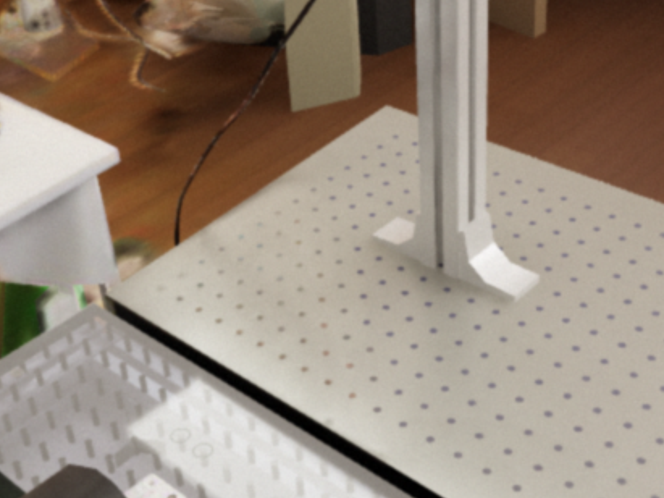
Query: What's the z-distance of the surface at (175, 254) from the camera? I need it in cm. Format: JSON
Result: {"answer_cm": 108.4}
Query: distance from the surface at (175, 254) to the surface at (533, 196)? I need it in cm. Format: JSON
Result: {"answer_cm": 33.9}
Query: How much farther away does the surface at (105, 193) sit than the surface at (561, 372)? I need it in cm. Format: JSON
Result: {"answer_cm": 172.7}
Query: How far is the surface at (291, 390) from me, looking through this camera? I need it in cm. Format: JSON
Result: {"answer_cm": 92.3}
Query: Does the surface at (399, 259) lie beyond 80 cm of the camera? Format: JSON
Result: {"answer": true}
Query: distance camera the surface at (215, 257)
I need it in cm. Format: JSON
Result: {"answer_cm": 107.6}
